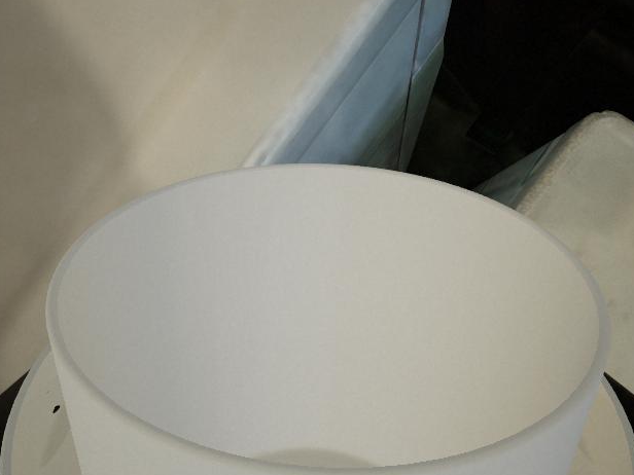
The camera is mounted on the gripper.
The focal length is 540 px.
**Does the spot at (63, 236) sit beyond the 26 centimeters mark from the camera? Answer yes or no.**
no

**What is the depth value of the washing machine panel at pixel (435, 6)? Give it in cm. Just the number.**
25.8

**How far from the camera would you say the spot at (620, 81) is? Give it in cm. Just the number.**
113.6

**Let me check the distance from the spot at (201, 107) to the washing machine panel at pixel (435, 6). Give it in cm. Just the number.**
13.4

**Report the depth value at the spot at (118, 55). Give it in cm. Just the number.**
20.1

